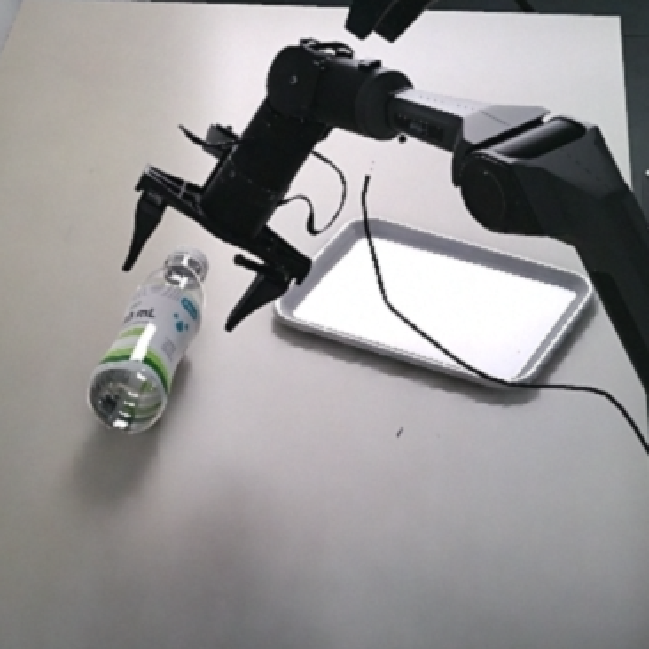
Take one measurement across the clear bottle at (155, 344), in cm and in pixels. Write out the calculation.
Physical size ≈ 6.2 cm
Edges: (120, 327), (182, 358)
Size in pixels = √((182 - 120)² + (358 - 327)²) = 69 px
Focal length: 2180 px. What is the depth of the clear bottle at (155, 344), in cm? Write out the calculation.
Distance from the camera = focal length · physical size / size in pixels = 2180 · 6.2 / 69 = 195.9 cm
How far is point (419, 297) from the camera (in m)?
2.05
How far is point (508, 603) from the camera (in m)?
1.71
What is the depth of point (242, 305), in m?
1.88
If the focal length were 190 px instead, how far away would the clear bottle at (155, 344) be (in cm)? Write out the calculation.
Distance from the camera = focal length · physical size / size in pixels = 190 · 6.2 / 69 = 17.1 cm
